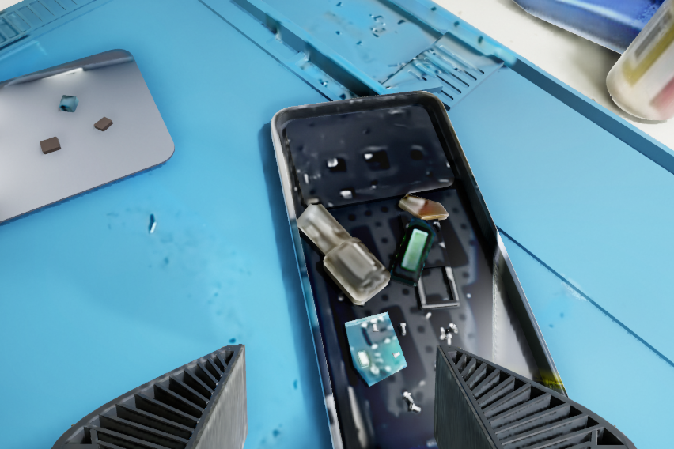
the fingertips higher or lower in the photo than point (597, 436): higher
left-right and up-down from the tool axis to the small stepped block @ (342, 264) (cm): 0.4 left; 2.2 up
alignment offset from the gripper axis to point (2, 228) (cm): 13.4 left; 3.3 up
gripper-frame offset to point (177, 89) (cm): 8.0 left; 9.0 up; 10.3 forward
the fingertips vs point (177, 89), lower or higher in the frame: lower
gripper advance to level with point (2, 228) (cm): 5.5
